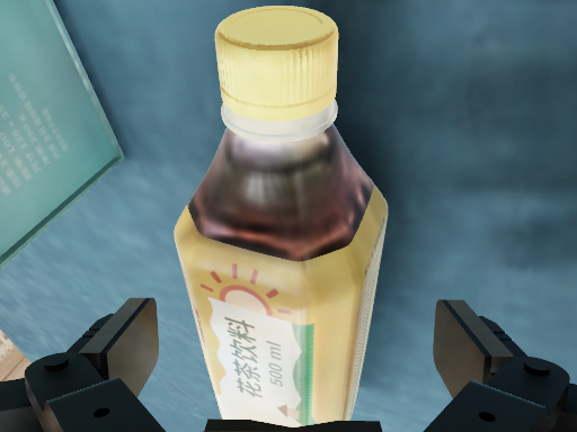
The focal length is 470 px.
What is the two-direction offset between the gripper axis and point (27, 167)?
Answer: 0.095 metres to the left; 0.046 metres up
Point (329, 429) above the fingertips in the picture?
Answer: No
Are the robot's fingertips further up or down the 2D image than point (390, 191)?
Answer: Down
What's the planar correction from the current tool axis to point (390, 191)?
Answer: 0.033 metres to the right; 0.038 metres up
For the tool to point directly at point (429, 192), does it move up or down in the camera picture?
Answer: Up
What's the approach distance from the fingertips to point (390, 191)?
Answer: Approx. 0.025 metres
